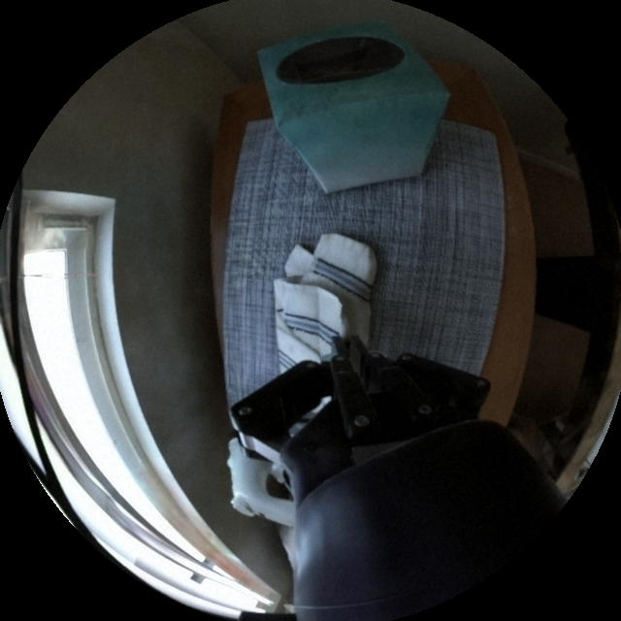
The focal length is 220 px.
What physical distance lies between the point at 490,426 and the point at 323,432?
0.06 m

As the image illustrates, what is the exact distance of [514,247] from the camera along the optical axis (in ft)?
0.55

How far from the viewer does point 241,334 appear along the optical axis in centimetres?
27.5

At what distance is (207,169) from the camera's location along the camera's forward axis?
331 millimetres

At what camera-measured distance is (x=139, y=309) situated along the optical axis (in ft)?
0.76

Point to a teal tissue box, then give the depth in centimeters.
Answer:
[319, 92], 8.5 centimeters

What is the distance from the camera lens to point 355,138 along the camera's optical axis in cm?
11.9

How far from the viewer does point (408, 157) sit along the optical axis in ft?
0.48

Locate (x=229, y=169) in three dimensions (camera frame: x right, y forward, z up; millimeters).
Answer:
(-110, 245, 192)

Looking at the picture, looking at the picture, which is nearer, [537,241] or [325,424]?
[325,424]

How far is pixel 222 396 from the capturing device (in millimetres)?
404

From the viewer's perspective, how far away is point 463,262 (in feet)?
0.62

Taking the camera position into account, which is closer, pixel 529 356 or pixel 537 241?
pixel 537 241

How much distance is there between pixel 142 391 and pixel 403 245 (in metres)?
0.37

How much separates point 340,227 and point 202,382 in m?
0.34

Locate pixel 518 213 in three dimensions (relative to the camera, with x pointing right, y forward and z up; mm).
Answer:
(241, 157, 112)

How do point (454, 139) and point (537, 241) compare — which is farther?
point (537, 241)

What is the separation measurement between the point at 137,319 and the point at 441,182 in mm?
403
